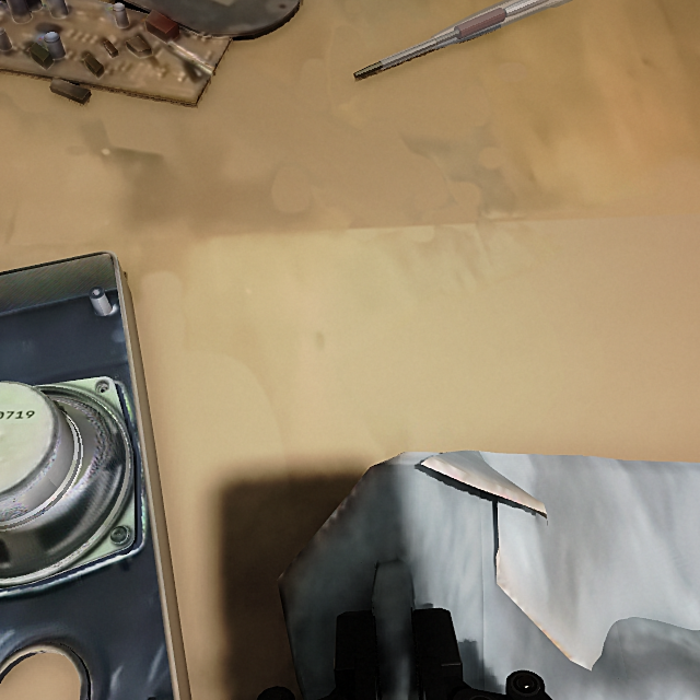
**Is it the clear handled screwdriver seen at column 514, row 11 or pixel column 511, row 654 that's farther from the camera?**
the clear handled screwdriver seen at column 514, row 11

**I need to know which is nearer the camera, pixel column 374, row 53 or pixel column 556, row 311.**
pixel column 556, row 311

**I'd like the distance from the camera to the brown circuit board seen at column 176, row 59.**
350 millimetres

**How much distance separates the camera from pixel column 540, row 12?**
378 millimetres

**Less than 170 millimetres from the camera: is that where pixel column 121, row 149 is? (yes/no)**
no

